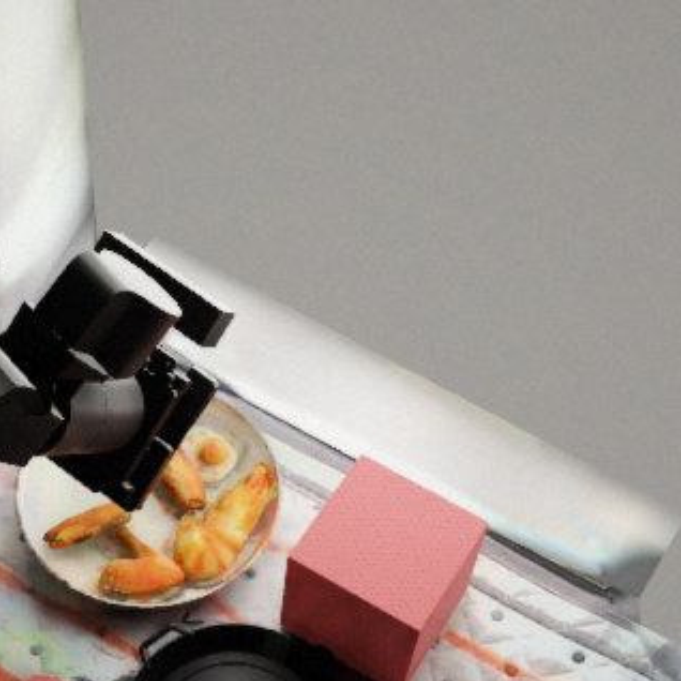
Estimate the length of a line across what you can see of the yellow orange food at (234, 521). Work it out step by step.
Physical size ≈ 8.4 cm
Edge pixels: (175, 563), (267, 499)
Size in pixels = √((267 - 175)² + (563 - 499)²) = 112 px
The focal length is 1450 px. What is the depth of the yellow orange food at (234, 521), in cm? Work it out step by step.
Distance from the camera = focal length × physical size / size in pixels = 1450 × 8.4 / 112 = 108.8 cm
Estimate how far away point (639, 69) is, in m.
0.853
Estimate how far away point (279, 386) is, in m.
1.176
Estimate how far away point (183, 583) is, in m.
1.040
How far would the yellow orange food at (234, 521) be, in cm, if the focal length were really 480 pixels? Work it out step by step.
Distance from the camera = focal length × physical size / size in pixels = 480 × 8.4 / 112 = 36.0 cm
